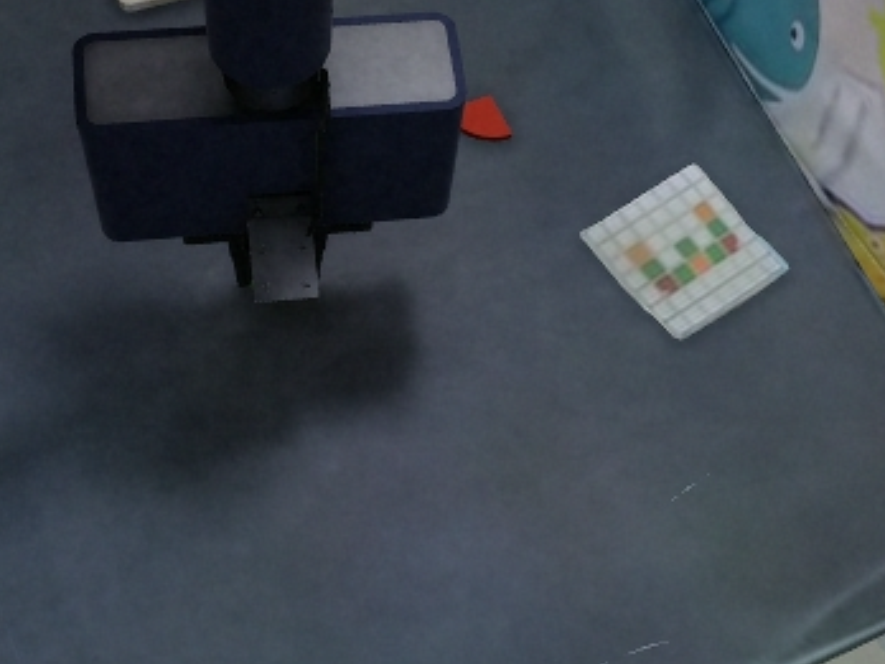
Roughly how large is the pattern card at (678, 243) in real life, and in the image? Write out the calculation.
True span ≈ 7.7 cm
Edges: (639, 196), (733, 309)
Apparent span = √((733 - 639)² + (309 - 196)²) = 147 px
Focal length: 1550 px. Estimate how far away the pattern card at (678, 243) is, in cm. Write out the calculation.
Distance = focal length × true span / apparent span = 1550 × 7.7 / 147 = 81.2 cm
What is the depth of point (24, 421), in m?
0.719
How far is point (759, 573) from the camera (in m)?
0.716
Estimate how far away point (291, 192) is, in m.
0.637
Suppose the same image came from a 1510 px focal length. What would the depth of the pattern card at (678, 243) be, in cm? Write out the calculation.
Distance = focal length × true span / apparent span = 1510 × 7.7 / 147 = 79.1 cm
